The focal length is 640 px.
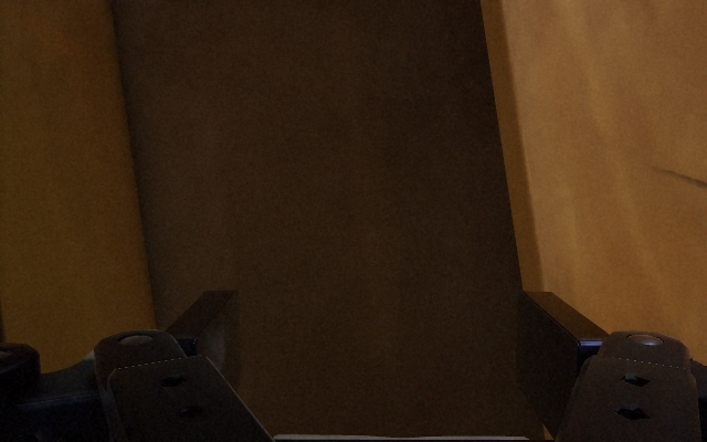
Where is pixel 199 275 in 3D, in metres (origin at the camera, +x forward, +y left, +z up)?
(0.391, 0.095, -0.034)

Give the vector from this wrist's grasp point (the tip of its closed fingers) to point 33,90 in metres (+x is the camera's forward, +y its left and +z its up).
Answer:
(0.127, 0.143, 0.081)

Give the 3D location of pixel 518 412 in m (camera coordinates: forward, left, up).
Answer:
(0.391, -0.101, -0.118)

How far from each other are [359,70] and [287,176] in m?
0.079

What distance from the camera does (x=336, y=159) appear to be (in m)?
0.393

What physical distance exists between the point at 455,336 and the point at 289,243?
0.117 metres

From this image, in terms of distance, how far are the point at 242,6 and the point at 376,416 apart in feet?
0.872

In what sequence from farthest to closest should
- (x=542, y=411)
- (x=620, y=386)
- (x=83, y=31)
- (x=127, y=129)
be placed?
(x=127, y=129) → (x=83, y=31) → (x=542, y=411) → (x=620, y=386)

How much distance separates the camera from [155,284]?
391 millimetres

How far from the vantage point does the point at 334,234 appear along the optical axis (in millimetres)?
392

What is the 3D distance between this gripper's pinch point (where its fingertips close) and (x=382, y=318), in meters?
0.248

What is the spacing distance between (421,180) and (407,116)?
0.041 m

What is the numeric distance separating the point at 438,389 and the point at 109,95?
262 millimetres

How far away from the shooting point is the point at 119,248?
0.348 metres

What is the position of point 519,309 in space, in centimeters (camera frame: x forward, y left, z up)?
(13.8, -3.6, -1.9)

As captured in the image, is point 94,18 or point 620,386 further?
point 94,18

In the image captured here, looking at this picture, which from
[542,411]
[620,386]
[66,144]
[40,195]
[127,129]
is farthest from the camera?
[127,129]

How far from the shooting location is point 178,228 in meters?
0.392

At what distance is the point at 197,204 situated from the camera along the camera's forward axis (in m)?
0.392

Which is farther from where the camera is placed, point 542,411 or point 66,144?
point 66,144

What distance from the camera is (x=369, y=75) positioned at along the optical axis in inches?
15.49

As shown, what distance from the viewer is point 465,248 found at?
1.287 ft

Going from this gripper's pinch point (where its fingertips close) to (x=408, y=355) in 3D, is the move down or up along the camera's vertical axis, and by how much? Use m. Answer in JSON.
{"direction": "down", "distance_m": 0.057}

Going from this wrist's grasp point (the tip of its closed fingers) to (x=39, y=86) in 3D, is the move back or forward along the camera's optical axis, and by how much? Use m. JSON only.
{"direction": "forward", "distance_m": 0.133}

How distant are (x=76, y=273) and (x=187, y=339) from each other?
21.1cm

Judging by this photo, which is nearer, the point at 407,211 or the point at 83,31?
the point at 83,31

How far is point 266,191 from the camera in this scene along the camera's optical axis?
1.287ft
